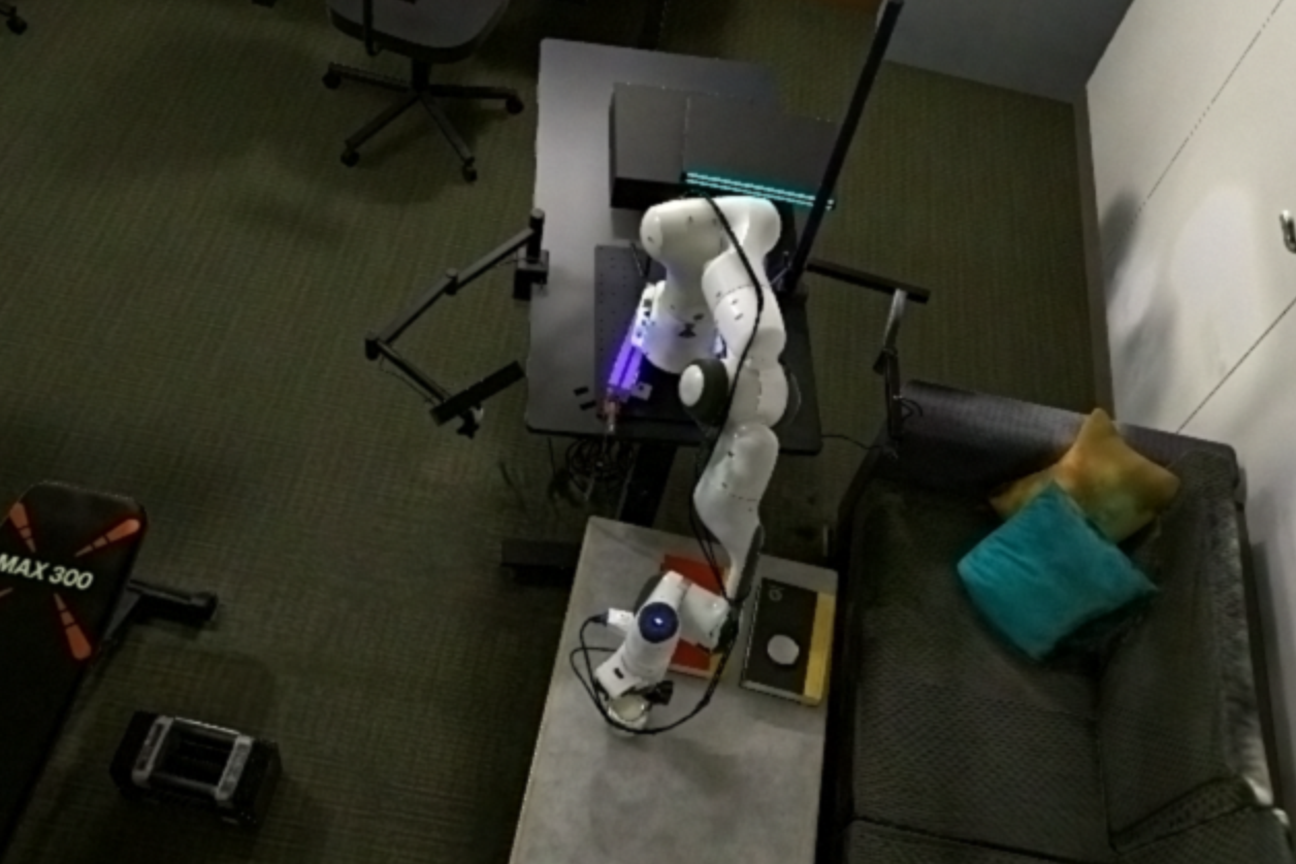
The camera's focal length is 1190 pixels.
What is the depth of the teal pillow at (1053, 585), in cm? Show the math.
Real span ≈ 30.5 cm
Edge pixels: (999, 528), (1102, 636)
Span in the image = √((1102 − 999)² + (636 − 528)²) = 149 px
Distance = focal length × real span / span in the image = 1190 × 30.5 / 149 = 243.6 cm
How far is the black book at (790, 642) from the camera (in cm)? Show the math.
Real span ≈ 16.4 cm
Edge pixels: (749, 635), (827, 649)
Span in the image = √((827 − 749)² + (649 − 635)²) = 79 px
Distance = focal length × real span / span in the image = 1190 × 16.4 / 79 = 247.0 cm
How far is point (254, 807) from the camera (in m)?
2.427
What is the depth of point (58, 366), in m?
3.114
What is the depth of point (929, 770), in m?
2.423
